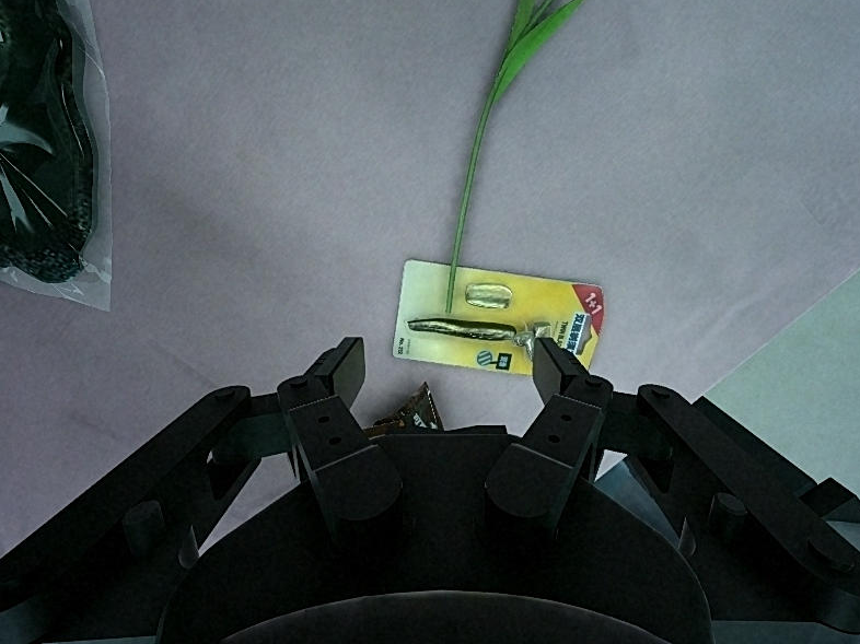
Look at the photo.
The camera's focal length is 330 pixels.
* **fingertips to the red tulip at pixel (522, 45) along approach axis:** 14.4 cm.
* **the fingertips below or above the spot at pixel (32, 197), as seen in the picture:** Below.
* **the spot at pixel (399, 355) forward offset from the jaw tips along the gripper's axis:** 14.8 cm.
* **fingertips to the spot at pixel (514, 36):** 24.4 cm.
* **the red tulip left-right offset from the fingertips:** Right by 5.5 cm.
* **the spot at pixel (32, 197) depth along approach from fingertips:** 13.7 cm.
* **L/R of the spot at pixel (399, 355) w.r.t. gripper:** Left.
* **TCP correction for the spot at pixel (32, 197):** Left by 32.6 cm, up by 7.3 cm.
